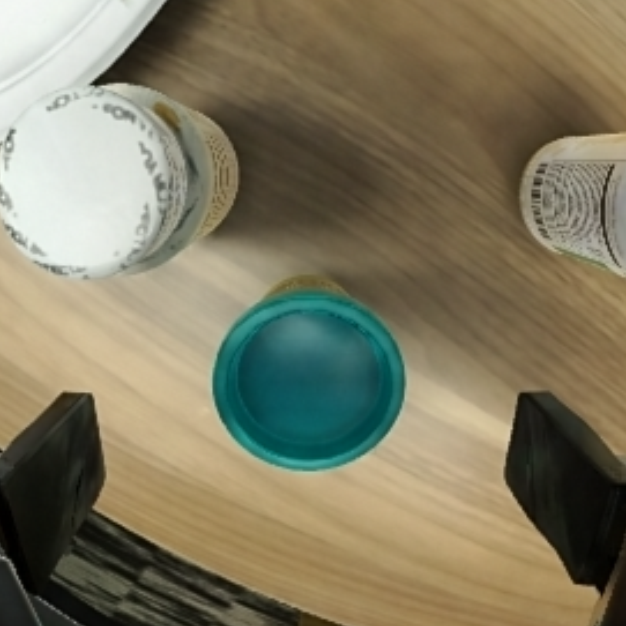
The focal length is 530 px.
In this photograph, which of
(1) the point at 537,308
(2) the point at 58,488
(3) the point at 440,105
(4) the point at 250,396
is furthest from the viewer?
(1) the point at 537,308

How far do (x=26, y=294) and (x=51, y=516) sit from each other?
0.437ft

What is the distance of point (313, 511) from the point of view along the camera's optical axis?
0.693ft

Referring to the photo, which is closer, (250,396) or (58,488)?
(58,488)

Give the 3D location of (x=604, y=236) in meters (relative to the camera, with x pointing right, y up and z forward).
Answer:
(0.076, 0.018, 0.122)

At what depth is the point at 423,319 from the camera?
18.9cm

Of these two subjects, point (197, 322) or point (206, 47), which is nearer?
point (206, 47)

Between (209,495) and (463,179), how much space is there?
0.520ft

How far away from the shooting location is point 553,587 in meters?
0.23

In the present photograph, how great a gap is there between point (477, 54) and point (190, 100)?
0.336 feet

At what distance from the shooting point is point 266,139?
0.561 ft

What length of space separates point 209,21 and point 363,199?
8.3cm

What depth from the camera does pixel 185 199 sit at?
0.367 ft

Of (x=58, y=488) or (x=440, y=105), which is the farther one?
(x=440, y=105)

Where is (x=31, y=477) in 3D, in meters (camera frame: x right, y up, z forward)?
(-0.043, -0.026, 0.071)

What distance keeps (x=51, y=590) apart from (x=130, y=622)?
5.376ft

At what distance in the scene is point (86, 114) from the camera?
0.291 feet

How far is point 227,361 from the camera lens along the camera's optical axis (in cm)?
13.3

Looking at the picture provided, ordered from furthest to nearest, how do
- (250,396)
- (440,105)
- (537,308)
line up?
(537,308)
(440,105)
(250,396)

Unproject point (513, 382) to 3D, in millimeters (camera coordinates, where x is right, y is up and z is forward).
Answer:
(79, -29, 198)

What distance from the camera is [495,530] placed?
0.714 ft

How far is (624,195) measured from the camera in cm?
10.9

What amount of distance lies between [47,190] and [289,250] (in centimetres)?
9.9
